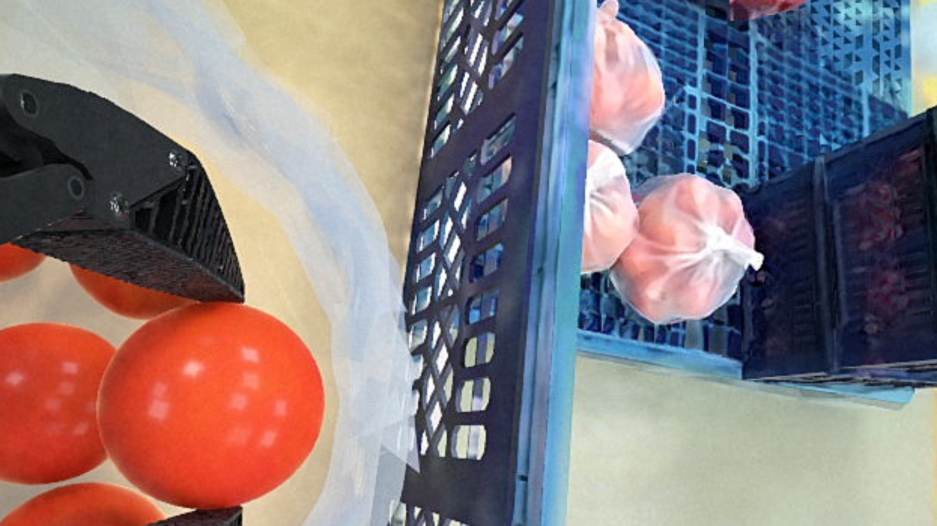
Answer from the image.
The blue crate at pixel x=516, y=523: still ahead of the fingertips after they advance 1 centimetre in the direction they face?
yes
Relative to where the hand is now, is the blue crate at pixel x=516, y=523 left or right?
right
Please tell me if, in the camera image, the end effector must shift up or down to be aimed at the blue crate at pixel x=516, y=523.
down
